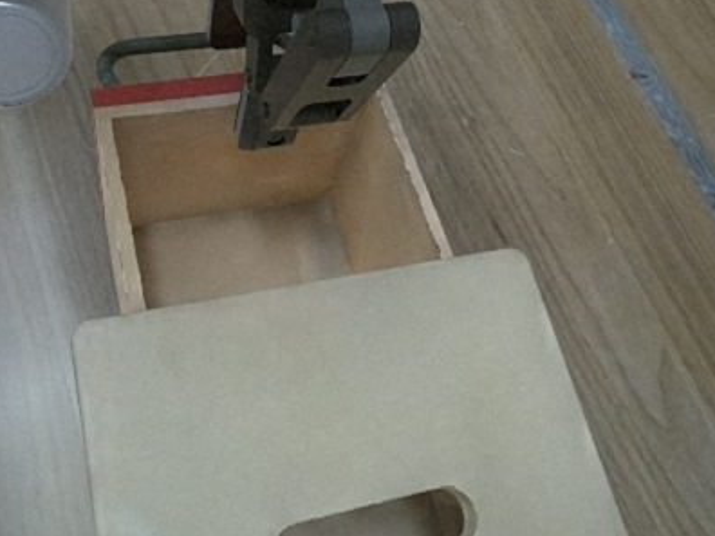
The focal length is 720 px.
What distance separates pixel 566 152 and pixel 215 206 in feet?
0.653

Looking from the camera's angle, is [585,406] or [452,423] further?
[585,406]

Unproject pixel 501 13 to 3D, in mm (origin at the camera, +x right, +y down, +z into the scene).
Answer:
(82, -150, 430)

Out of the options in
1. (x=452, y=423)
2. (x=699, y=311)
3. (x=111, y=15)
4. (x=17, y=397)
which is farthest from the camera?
(x=699, y=311)

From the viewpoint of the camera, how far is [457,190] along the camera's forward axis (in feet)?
1.256

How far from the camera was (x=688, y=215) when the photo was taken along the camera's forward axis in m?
0.420

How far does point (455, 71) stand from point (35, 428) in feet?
0.932

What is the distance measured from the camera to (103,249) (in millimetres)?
318

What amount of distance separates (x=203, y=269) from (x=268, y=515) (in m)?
0.147

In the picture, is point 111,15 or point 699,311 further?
point 699,311

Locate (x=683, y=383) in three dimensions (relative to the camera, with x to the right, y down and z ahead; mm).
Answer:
(157, 55, 385)

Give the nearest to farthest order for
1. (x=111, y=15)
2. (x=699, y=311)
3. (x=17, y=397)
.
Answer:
1. (x=17, y=397)
2. (x=111, y=15)
3. (x=699, y=311)

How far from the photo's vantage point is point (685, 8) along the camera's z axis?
47.2 centimetres

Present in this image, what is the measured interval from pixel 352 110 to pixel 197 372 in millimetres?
87

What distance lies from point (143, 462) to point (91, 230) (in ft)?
0.517

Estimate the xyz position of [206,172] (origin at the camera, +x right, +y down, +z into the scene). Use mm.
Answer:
(-64, -41, 298)

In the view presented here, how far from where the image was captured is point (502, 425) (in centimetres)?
22.8

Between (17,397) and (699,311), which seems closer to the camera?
(17,397)

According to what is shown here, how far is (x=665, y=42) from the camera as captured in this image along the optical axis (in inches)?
18.03

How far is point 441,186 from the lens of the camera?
381 mm

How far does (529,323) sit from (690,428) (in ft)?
0.594

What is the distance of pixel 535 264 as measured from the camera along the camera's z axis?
382 millimetres

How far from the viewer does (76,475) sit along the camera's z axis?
28.7 cm
